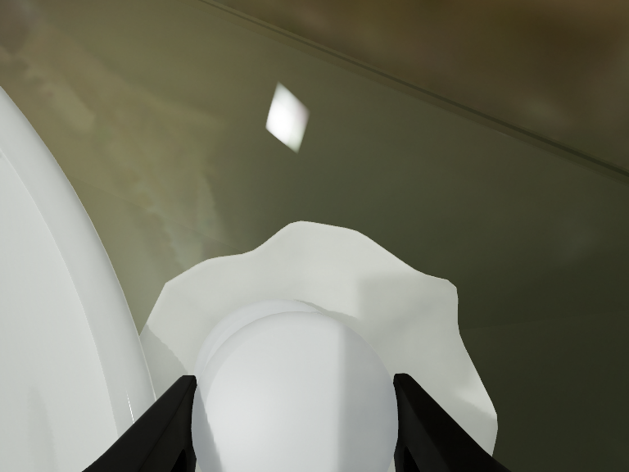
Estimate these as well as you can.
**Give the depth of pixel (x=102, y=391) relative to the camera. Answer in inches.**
5.2 in

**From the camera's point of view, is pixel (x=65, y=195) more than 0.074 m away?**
yes

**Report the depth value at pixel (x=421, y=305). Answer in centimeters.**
14.7 cm

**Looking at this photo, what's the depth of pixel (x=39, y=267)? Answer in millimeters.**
156 mm

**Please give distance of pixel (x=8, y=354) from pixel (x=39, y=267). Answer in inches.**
2.6 in

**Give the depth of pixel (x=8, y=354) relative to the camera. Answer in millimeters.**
198 mm

